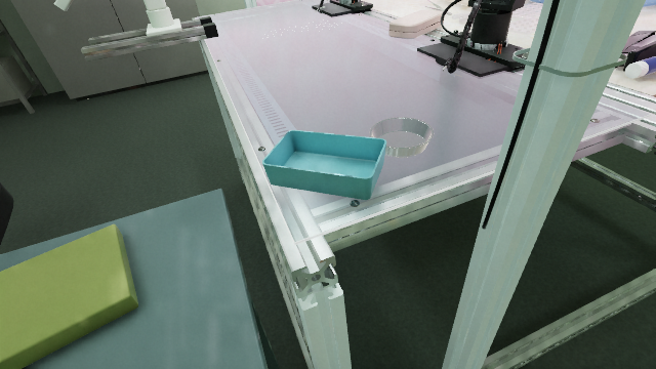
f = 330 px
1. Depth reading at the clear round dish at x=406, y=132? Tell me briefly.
The depth of the clear round dish at x=406, y=132 is 17 inches.
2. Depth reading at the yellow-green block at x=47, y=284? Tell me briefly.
The depth of the yellow-green block at x=47, y=284 is 16 inches.
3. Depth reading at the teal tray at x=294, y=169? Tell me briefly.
The depth of the teal tray at x=294, y=169 is 13 inches.
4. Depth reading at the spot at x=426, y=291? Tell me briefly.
The depth of the spot at x=426, y=291 is 43 inches.
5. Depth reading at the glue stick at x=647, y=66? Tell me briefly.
The depth of the glue stick at x=647, y=66 is 19 inches.
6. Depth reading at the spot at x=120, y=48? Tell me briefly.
The depth of the spot at x=120, y=48 is 34 inches.
